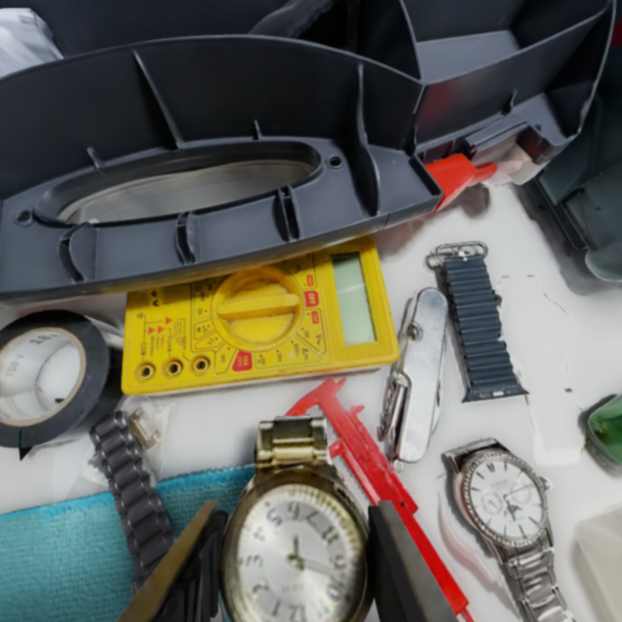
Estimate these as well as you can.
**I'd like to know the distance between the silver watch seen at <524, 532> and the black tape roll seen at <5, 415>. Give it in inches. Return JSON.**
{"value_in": 9}

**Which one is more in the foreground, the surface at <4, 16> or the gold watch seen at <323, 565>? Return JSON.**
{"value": "gold watch seen at <323, 565>"}

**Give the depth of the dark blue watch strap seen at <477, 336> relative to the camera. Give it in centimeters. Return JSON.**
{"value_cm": 14}

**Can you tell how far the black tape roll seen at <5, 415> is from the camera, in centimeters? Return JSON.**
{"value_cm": 11}

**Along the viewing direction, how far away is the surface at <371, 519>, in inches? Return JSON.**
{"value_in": 3}

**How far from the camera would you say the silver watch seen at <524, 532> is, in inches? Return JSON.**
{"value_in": 4}

